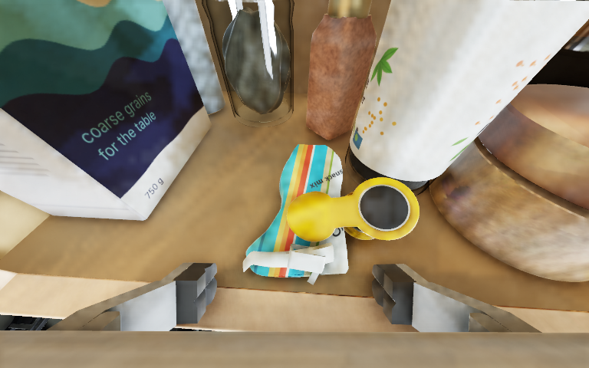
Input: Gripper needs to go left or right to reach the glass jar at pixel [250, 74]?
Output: For the glass jar at pixel [250, 74], it's left.
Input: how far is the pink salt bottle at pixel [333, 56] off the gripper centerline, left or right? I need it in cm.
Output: 3.2 centimeters to the right, approximately.
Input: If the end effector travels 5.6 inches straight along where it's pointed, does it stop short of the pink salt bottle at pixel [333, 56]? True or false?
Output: false
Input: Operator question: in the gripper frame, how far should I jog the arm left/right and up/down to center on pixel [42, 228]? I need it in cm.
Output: Shift 18.2 centimeters to the left and 1.3 centimeters up.
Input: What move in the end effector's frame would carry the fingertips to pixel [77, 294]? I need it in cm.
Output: In the gripper's frame, the offset from the fingertips to pixel [77, 294] is 12.0 centimeters to the left, 1.4 centimeters down and 0.8 centimeters forward.
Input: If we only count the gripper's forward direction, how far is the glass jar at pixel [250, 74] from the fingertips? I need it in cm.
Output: The glass jar at pixel [250, 74]: 8.3 centimeters.
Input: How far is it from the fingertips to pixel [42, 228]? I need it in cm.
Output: That's about 18.7 centimeters.
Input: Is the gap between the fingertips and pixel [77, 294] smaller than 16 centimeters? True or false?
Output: true
